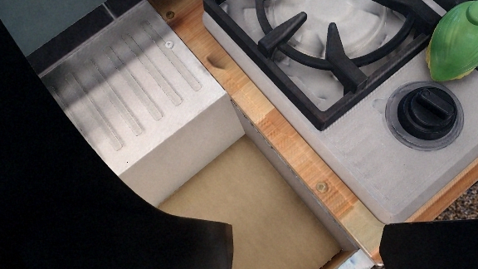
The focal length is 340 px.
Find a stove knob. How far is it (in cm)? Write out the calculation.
Location: (417, 111)
Opposite edges: (427, 86), (427, 140)
Size in pixels = 140 − 86 = 54 px
Real size ≈ 3.4 cm
Distance from the camera = focal length × real size ÷ size in pixels = 340 × 3.4 ÷ 54 = 21.4 cm
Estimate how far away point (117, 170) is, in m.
0.249
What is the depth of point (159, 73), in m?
0.267
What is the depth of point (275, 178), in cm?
32.8
